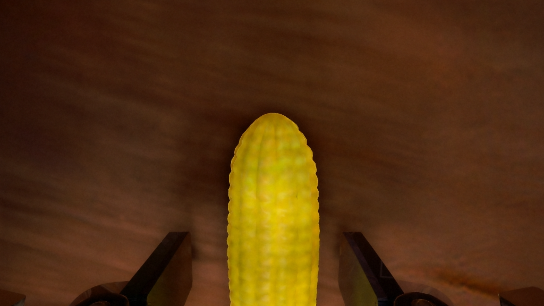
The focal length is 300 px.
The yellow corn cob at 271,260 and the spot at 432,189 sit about 6.9 centimetres from each other.
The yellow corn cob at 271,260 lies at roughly 8.4 centimetres from the camera.
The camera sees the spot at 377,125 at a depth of 10.7 centimetres.
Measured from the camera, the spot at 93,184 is 11.1 centimetres away.
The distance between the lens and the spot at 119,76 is 10.4 centimetres.
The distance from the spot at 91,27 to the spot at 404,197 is 12.7 centimetres.
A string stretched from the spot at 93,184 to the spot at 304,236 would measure 8.1 centimetres.
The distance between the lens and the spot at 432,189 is 11.2 centimetres.
